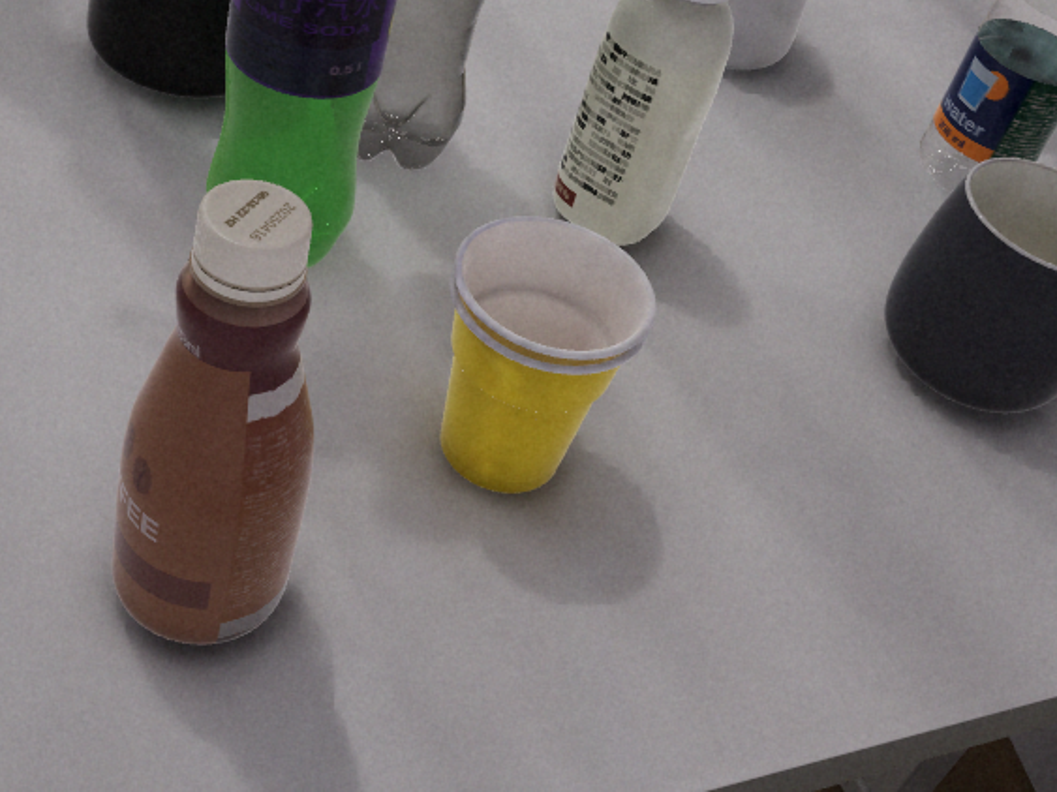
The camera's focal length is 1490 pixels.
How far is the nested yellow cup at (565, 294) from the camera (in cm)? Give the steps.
True size ≈ 7.4 cm
Edges: (454, 258), (653, 324)
Size in the image = √((653 − 454)² + (324 − 258)²) = 210 px
Distance from the camera = focal length × true size / size in the image = 1490 × 7.4 / 210 = 52.5 cm
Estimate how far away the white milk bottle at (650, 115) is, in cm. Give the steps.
True size ≈ 5.6 cm
Edges: (583, 90), (698, 133)
Size in the image = √((698 − 583)² + (133 − 90)²) = 123 px
Distance from the camera = focal length × true size / size in the image = 1490 × 5.6 / 123 = 67.8 cm
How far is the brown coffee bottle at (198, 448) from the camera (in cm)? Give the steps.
True size ≈ 5.7 cm
Edges: (124, 439), (313, 463)
Size in the image = √((313 − 124)² + (463 − 439)²) = 191 px
Distance from the camera = focal length × true size / size in the image = 1490 × 5.7 / 191 = 44.5 cm
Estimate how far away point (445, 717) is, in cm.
49.6
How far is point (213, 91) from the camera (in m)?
0.702
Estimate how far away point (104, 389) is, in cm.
56.4
